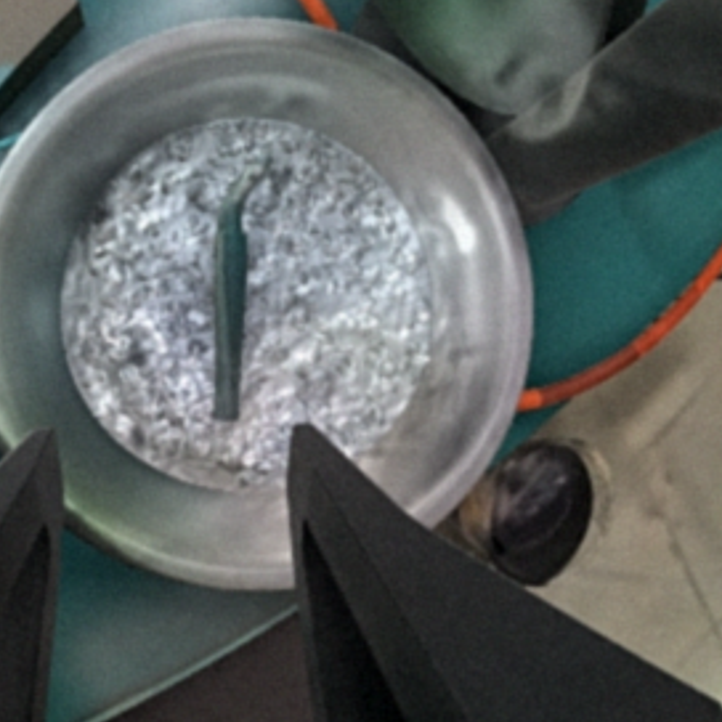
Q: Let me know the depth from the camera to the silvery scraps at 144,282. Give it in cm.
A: 17.5 cm
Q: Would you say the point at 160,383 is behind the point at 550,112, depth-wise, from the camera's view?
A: yes
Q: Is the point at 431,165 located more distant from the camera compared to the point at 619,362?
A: no
